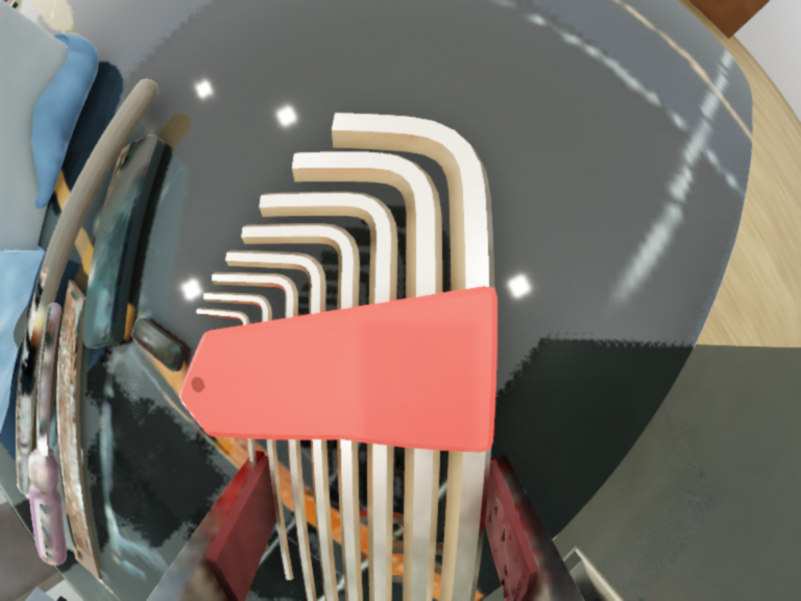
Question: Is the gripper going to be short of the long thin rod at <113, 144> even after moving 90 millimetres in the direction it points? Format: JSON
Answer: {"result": false}

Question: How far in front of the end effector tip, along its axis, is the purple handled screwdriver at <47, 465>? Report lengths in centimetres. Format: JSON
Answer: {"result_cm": 1}

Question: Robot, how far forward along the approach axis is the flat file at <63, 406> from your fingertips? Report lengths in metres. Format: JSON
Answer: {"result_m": 0.03}

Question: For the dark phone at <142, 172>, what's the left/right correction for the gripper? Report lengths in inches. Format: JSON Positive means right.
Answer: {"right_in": -5}

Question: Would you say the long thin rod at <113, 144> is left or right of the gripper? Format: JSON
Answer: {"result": "left"}

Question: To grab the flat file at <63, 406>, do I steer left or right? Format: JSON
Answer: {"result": "left"}

